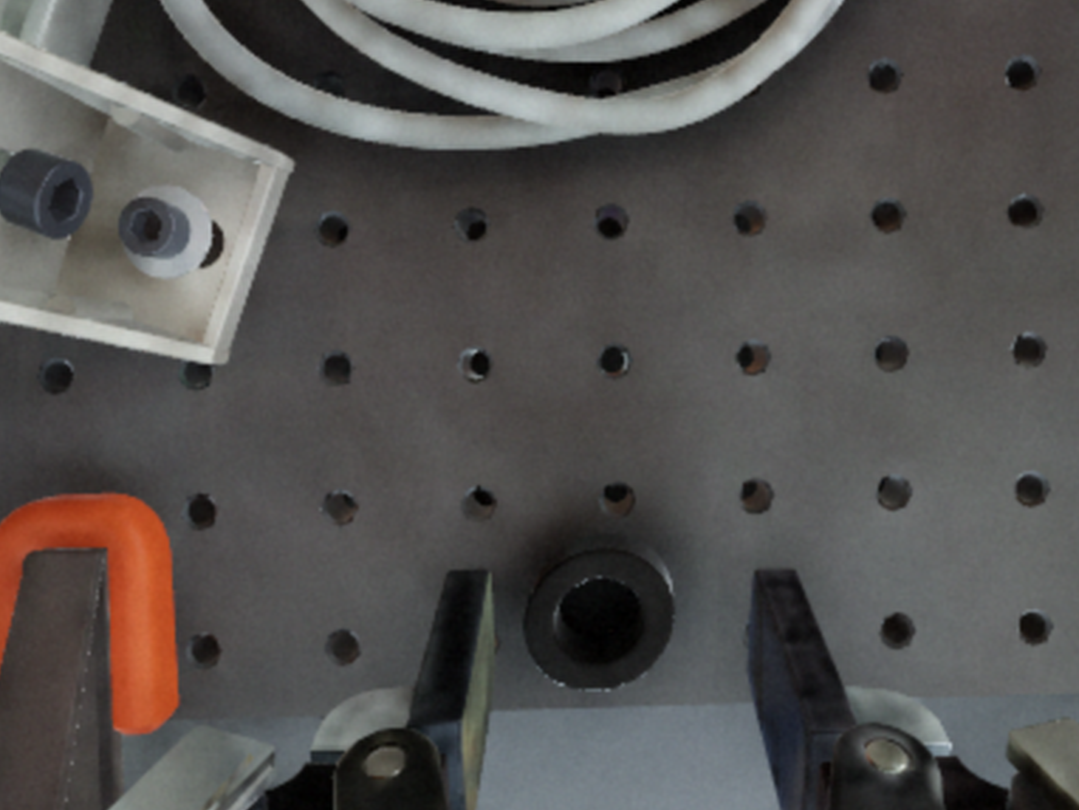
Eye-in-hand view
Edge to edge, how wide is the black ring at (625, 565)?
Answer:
0.025 m
